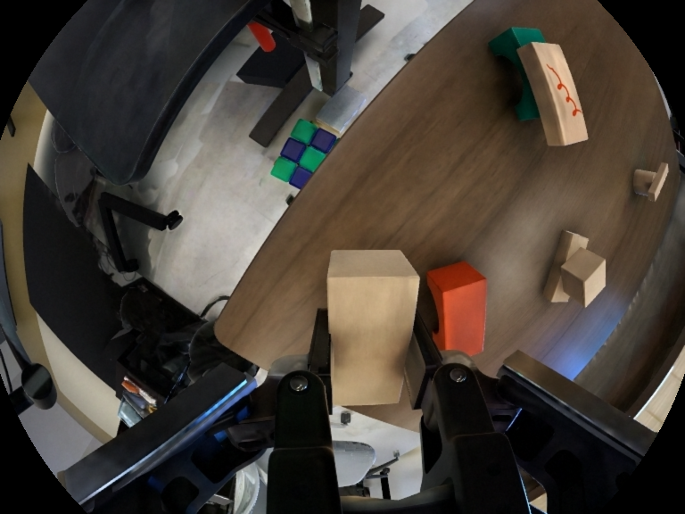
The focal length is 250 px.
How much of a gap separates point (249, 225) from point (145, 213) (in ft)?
1.354

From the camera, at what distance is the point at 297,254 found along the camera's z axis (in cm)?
15.2

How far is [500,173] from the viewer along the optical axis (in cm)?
13.6

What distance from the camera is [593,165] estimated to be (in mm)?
130

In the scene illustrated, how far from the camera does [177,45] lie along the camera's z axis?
0.082 meters

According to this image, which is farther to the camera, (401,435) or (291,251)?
(401,435)

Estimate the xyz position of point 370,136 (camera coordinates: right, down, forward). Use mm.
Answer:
(16, -68, 129)

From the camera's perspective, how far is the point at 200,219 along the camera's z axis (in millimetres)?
833

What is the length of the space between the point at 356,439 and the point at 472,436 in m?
1.784

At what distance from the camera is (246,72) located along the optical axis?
0.580m

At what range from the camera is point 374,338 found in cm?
8.1

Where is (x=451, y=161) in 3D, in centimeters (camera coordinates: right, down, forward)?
(6.6, -5.8, 13.4)

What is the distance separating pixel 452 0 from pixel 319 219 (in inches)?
45.47

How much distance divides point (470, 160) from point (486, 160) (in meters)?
0.013

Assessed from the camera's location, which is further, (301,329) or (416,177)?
(301,329)

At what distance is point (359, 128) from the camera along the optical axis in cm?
12.7

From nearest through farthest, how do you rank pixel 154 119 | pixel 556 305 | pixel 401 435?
1. pixel 154 119
2. pixel 556 305
3. pixel 401 435
